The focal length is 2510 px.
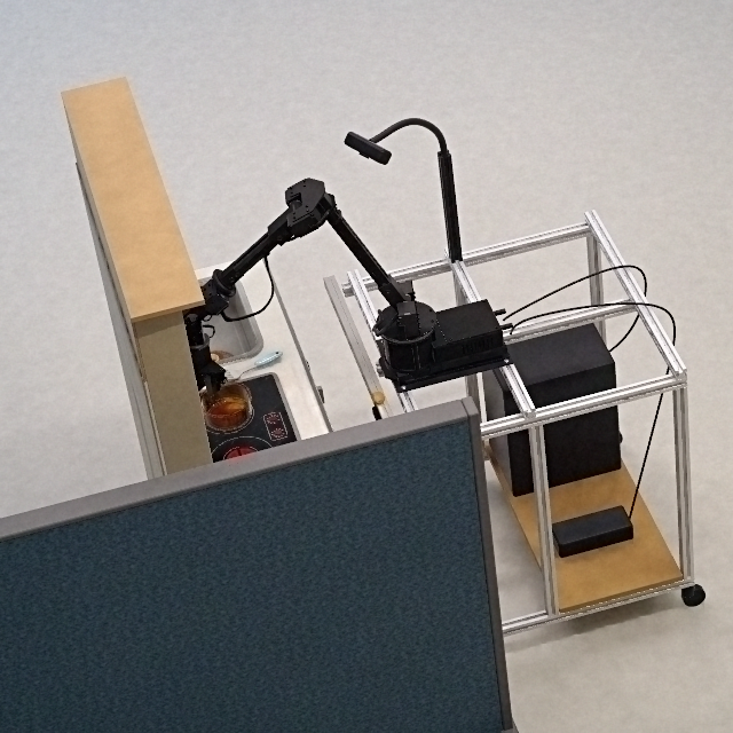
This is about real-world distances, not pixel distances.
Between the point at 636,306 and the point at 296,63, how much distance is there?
1.89 meters

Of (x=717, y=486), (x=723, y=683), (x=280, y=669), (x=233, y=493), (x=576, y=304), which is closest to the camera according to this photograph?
(x=233, y=493)

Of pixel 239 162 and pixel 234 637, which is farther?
pixel 239 162

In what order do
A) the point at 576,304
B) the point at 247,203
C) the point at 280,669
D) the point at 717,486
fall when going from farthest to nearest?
the point at 247,203 → the point at 576,304 → the point at 717,486 → the point at 280,669

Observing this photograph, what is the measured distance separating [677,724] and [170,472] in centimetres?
99.9

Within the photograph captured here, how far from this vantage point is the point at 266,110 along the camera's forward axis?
5802mm

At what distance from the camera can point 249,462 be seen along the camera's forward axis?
378.3 centimetres

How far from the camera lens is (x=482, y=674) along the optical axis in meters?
4.17

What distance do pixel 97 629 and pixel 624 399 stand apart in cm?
93.9

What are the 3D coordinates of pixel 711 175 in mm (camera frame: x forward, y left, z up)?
(5425, -746, 412)

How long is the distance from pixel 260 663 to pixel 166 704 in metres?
0.17

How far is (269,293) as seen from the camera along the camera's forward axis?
14.524 feet

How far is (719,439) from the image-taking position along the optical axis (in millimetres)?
4792

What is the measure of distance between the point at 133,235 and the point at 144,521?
44.9 cm

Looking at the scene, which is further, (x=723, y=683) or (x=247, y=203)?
(x=247, y=203)

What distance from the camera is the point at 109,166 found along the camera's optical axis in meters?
4.02

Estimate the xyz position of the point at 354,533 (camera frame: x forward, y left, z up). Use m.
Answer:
(3.901, 0.019, -0.259)

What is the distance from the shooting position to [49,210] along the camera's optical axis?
5.60 metres

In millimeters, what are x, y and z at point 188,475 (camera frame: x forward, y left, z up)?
(3775, 268, -164)

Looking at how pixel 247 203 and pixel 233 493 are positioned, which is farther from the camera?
pixel 247 203

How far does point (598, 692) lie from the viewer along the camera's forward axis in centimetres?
434.1

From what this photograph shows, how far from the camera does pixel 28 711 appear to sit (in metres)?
3.96

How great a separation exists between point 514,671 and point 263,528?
2.458 ft
